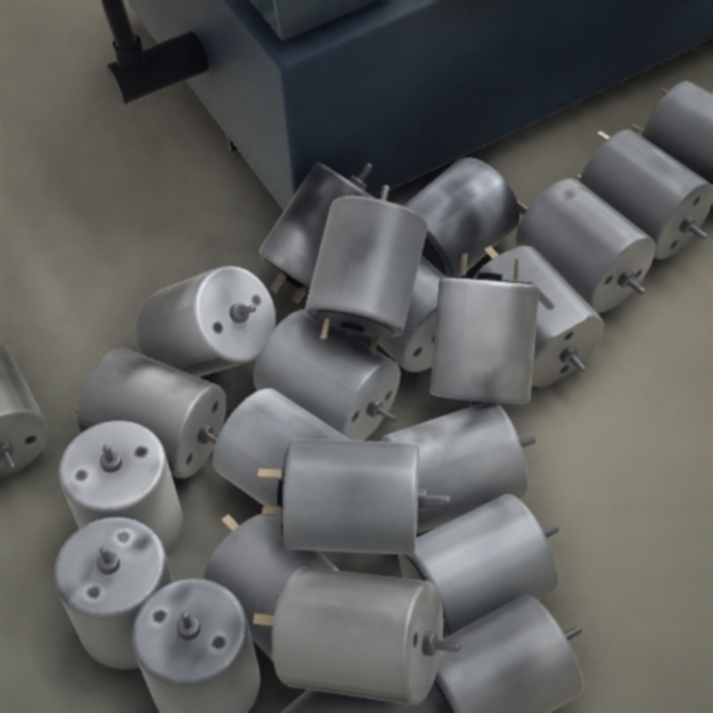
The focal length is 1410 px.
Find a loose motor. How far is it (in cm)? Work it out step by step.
Position in the image: (327, 517)
Opposite edges: (277, 493), (449, 500)
Size in the image = sqrt((449 - 277)^2 + (500 - 493)^2) = 172 px
Actual size ≈ 3.7 cm
Distance = focal length * actual size / size in the image = 1410 * 3.7 / 172 = 30.3 cm
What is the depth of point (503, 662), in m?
0.289
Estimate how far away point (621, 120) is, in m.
0.411
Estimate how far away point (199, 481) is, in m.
0.346
